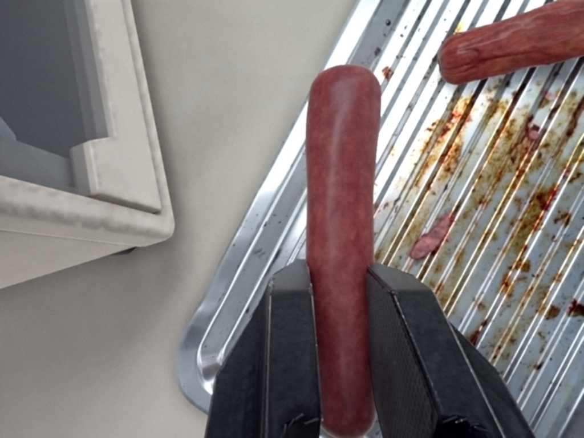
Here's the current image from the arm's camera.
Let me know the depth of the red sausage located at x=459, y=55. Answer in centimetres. 13.9cm
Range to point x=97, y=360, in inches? 7.0in
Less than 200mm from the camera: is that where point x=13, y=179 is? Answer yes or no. Yes
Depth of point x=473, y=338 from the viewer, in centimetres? 14.2cm
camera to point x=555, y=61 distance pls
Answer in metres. 0.137m
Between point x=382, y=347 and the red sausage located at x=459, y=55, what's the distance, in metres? 0.102m
